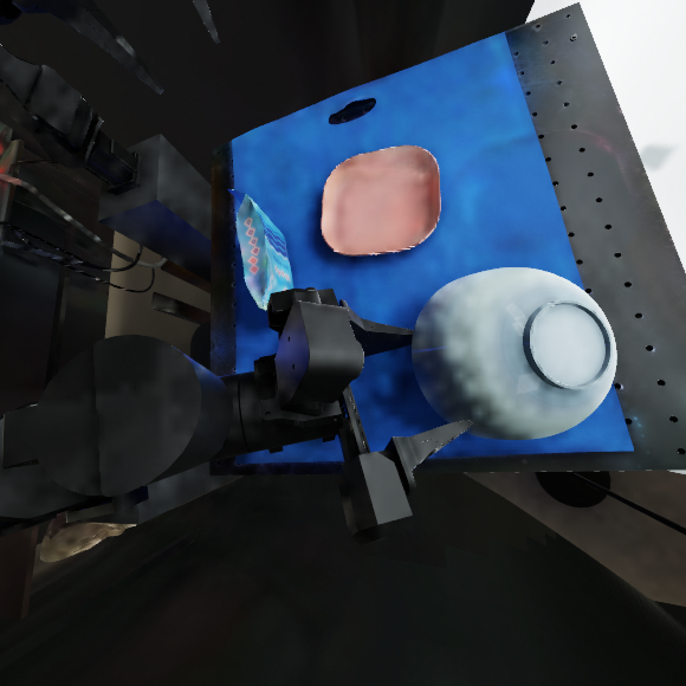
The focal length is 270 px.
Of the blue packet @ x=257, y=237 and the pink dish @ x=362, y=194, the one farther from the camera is the pink dish.
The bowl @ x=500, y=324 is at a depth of 18.7 centimeters.
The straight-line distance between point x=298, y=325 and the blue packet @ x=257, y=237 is 18.9 centimeters.
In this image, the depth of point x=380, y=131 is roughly 35.6 centimeters.
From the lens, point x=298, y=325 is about 14.6 centimeters away.
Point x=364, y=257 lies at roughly 33.0 centimeters from the camera.
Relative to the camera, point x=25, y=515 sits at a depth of 12.5 centimeters.
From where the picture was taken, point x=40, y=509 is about 12.9 centimeters away.
